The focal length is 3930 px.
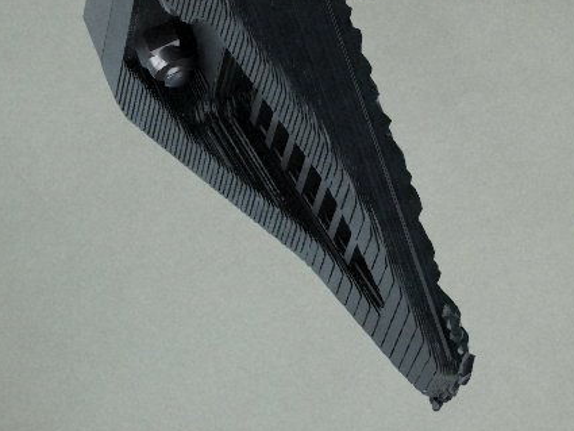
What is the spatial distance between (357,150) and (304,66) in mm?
14

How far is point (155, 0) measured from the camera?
56.9cm

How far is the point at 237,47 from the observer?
1.794 ft

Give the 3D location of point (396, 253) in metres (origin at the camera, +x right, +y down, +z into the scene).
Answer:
(0.015, 0.005, 0.545)

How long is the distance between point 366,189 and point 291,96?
0.054 feet

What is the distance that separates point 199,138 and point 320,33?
45mm

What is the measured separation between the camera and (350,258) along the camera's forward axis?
1.846ft

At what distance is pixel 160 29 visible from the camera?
0.577m

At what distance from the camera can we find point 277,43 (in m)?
0.542

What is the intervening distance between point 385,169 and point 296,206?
0.100 ft

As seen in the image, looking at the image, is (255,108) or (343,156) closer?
(343,156)

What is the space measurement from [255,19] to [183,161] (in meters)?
0.053

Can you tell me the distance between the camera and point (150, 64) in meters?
0.578

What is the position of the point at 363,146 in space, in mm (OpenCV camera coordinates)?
(11, -10, 544)

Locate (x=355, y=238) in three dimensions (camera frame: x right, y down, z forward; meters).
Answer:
(0.010, 0.003, 0.552)

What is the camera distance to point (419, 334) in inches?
21.55

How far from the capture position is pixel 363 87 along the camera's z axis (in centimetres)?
54.5

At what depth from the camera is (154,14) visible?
573 millimetres

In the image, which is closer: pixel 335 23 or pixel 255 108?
pixel 335 23
